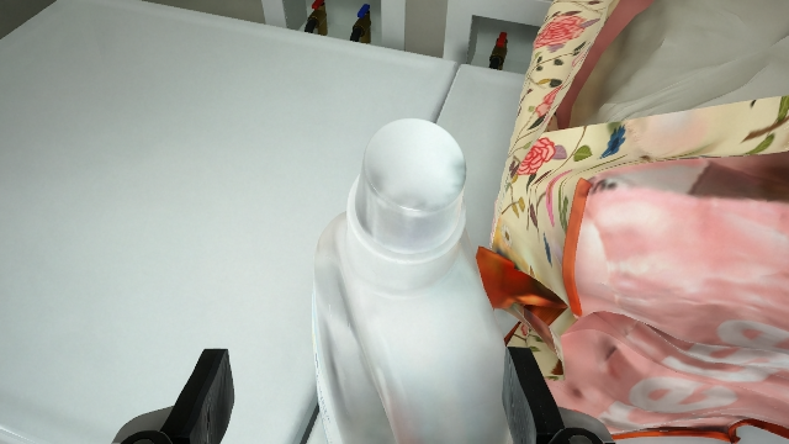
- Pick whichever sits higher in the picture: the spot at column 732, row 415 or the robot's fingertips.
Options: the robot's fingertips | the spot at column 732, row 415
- the robot's fingertips
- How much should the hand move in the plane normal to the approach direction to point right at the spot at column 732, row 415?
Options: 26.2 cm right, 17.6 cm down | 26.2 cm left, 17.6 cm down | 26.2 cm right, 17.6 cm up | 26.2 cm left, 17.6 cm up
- 26.2 cm right, 17.6 cm down
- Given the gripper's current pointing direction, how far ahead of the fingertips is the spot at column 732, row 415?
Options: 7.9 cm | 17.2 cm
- 17.2 cm
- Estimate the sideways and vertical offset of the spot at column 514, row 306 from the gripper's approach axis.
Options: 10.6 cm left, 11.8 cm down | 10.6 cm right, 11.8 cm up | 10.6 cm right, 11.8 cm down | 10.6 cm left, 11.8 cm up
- 10.6 cm right, 11.8 cm down
